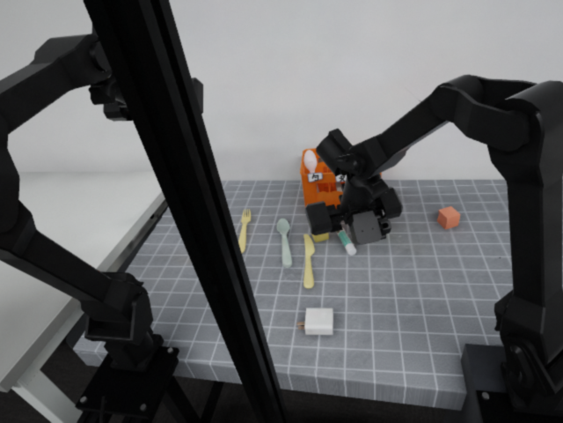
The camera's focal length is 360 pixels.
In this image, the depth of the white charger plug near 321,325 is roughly 645 mm.
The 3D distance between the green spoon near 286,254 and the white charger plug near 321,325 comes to 224 mm.
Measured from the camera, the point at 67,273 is 459 mm away.
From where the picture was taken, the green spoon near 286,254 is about 833 mm away.
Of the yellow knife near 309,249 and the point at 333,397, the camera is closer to the yellow knife near 309,249.
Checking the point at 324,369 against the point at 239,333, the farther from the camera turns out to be the point at 324,369.
